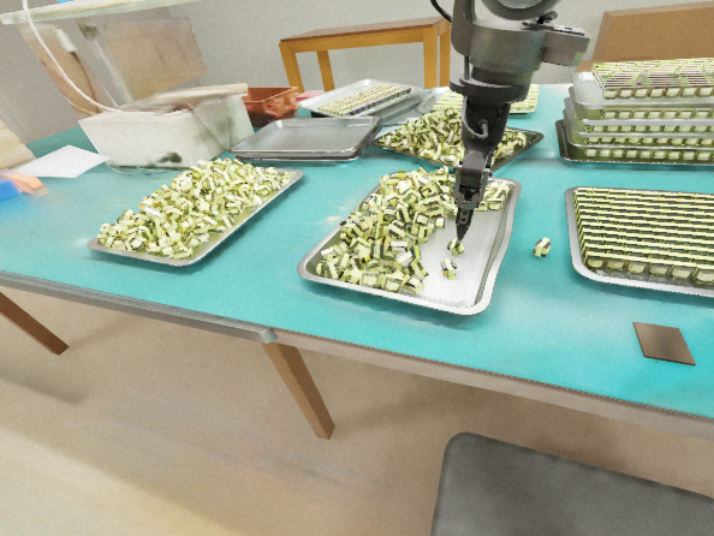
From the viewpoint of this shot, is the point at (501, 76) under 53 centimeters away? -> yep
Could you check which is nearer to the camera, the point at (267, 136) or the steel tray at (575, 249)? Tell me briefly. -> The steel tray at (575, 249), I think.
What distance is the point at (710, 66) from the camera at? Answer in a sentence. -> I'd estimate 59.8 centimeters.
